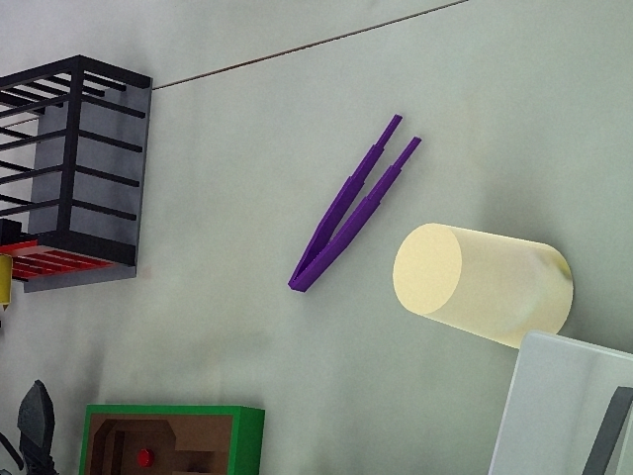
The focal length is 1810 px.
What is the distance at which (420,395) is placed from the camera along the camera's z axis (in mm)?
1086

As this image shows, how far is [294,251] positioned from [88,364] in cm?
22.1

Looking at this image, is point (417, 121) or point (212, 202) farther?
point (212, 202)

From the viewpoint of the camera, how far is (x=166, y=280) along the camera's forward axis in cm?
128.1

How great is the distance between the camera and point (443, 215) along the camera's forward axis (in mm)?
1101

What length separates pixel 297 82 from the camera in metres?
1.221

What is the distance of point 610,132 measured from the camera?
102.0 cm

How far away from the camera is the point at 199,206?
1271 mm

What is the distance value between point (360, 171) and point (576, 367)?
227 mm

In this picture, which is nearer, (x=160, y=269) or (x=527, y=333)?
(x=527, y=333)

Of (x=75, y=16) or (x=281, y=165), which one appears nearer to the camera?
(x=281, y=165)

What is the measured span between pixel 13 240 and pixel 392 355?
33.7 cm

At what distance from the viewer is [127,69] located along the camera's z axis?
132.1cm

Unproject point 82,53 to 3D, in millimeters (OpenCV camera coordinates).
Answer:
(-182, -143, 1411)

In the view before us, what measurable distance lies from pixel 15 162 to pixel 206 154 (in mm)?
237

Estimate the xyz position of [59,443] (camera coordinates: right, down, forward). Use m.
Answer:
(-0.189, 0.152, 1.335)

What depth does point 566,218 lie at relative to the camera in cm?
103.1

